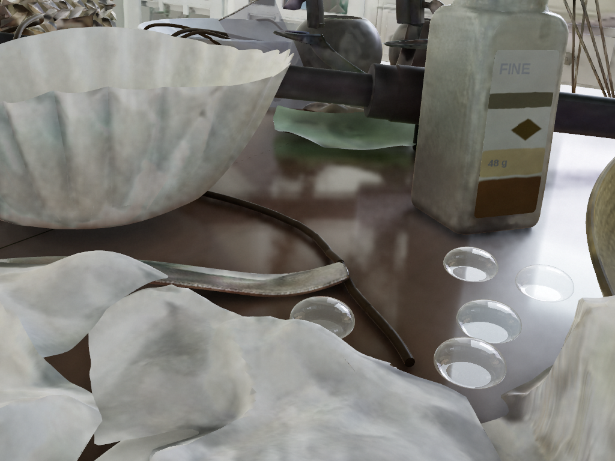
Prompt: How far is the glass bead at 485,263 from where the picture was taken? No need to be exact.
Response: around 9 inches

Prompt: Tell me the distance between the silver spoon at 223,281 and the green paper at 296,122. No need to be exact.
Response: around 9 inches

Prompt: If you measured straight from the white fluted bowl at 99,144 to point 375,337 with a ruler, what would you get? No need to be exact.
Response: around 4 inches

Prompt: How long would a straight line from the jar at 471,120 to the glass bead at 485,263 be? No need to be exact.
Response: around 2 inches

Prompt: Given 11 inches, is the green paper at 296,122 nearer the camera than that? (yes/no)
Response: no

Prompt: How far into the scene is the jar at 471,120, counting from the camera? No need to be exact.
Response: around 10 inches

